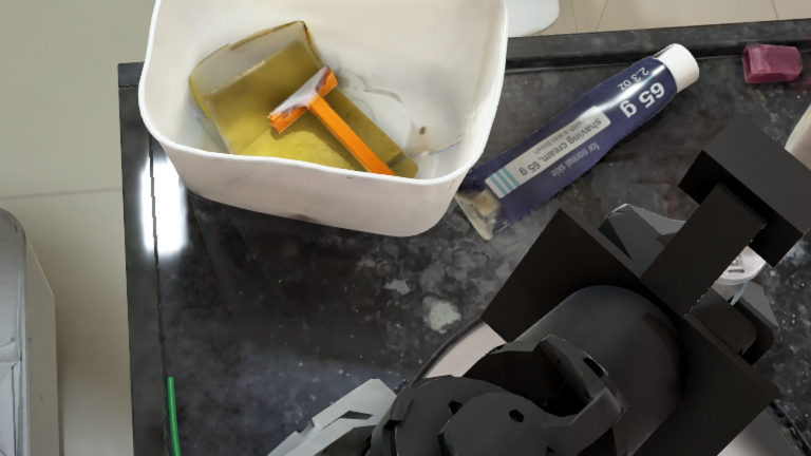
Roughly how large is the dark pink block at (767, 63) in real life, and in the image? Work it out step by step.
Actual span ≈ 3.5 cm
Edge pixels: (742, 63), (801, 63)
Span in the image = 801 − 742 = 59 px
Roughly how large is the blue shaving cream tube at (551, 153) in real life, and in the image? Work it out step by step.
Actual span ≈ 15.3 cm
Edge pixels: (465, 215), (670, 71)
Span in the image = √((670 − 465)² + (215 − 71)²) = 251 px
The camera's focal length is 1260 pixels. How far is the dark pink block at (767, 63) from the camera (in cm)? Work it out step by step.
Depth = focal length × actual span / span in the image = 1260 × 3.5 / 59 = 74.7 cm
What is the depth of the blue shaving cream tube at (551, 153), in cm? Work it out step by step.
Depth = focal length × actual span / span in the image = 1260 × 15.3 / 251 = 76.8 cm
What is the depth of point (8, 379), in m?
1.327
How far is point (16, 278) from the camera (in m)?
1.375
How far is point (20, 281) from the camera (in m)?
1.374
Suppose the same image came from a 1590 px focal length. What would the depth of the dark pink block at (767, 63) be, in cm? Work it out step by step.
Depth = focal length × actual span / span in the image = 1590 × 3.5 / 59 = 94.3 cm
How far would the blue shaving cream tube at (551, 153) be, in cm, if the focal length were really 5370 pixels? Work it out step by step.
Depth = focal length × actual span / span in the image = 5370 × 15.3 / 251 = 327.3 cm
